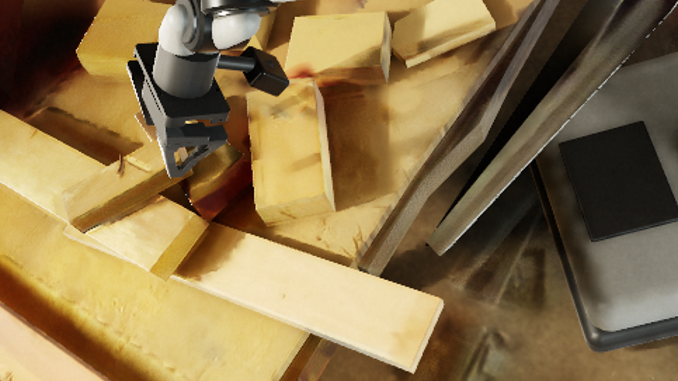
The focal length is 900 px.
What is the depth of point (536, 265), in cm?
170.2
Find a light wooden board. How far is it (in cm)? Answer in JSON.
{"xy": [258, 266], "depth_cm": 94.2}
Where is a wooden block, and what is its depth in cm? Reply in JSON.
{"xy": [146, 180], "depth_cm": 94.3}
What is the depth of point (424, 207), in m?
1.819
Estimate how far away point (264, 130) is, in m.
0.986
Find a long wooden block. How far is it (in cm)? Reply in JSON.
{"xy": [23, 152], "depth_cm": 106.5}
